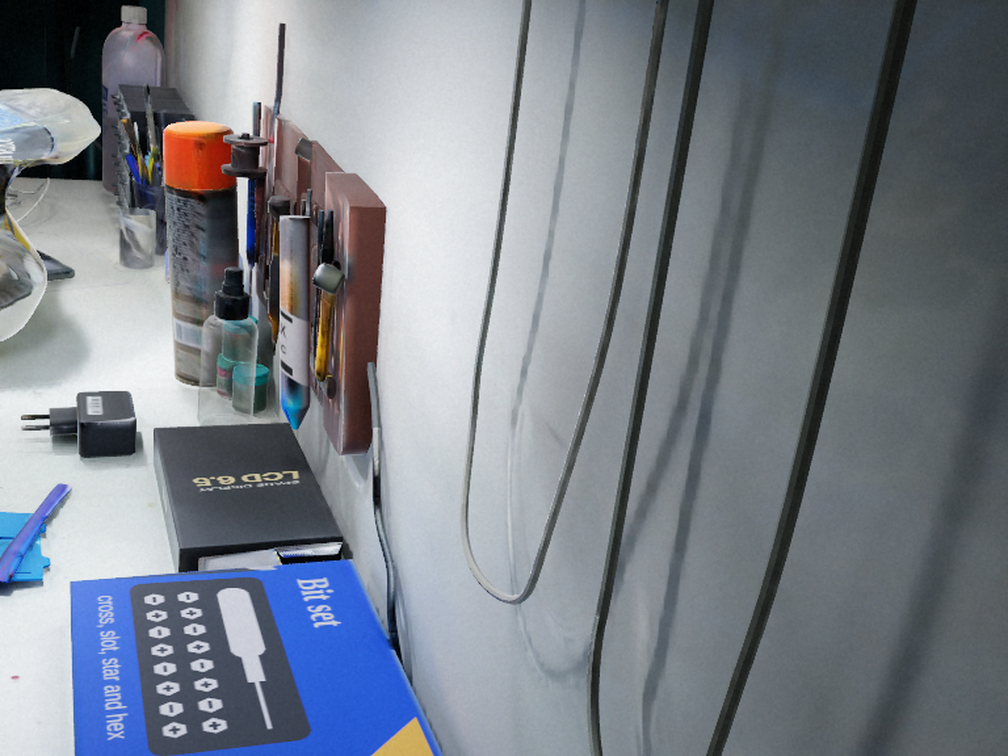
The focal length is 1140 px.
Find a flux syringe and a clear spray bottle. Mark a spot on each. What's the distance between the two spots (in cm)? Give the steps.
Flux syringe: at (290, 292), depth ≈ 68.6 cm
Clear spray bottle: at (225, 383), depth ≈ 83.3 cm
Difference across the image ≈ 9.4 cm
Depth difference = 83.3 - 68.6 = 14.7 cm
Distance = √(difference across the image² + depth difference²) = √(9.4² + 14.7²) = 17.4 cm
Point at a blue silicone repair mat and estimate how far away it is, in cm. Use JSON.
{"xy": [29, 566], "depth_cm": 63.9}
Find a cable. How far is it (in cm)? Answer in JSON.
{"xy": [516, 95], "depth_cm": 39.1}
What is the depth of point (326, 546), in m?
0.662
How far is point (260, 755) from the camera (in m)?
0.484
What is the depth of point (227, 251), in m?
0.899
